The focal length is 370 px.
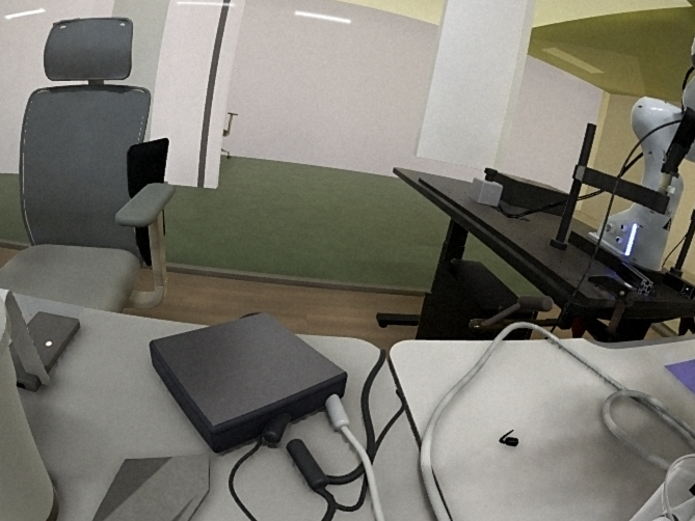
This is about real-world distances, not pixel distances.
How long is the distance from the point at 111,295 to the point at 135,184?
34.4cm

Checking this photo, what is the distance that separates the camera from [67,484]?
16.8 centimetres

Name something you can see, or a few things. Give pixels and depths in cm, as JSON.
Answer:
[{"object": "flat grey polygon", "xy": [160, 515], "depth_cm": 17.1}]

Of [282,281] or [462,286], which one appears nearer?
[462,286]

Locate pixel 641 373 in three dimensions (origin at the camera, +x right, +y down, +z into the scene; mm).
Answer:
(406, 163, 389)

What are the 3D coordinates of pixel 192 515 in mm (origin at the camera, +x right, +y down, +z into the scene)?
(-98, 158, 180)

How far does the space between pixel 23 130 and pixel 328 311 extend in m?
1.541

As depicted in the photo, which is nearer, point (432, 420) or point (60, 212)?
point (432, 420)

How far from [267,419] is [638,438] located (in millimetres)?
368

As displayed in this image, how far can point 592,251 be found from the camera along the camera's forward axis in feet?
2.508

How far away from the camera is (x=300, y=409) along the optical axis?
0.271 meters

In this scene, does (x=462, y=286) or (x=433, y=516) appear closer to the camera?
(x=433, y=516)

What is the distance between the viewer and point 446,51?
161.6 cm

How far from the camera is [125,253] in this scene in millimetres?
1061

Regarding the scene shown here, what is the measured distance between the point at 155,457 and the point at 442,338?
46.40 inches

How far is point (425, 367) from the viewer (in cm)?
37.1

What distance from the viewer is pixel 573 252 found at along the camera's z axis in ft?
2.507

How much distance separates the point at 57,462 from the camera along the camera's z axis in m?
0.180
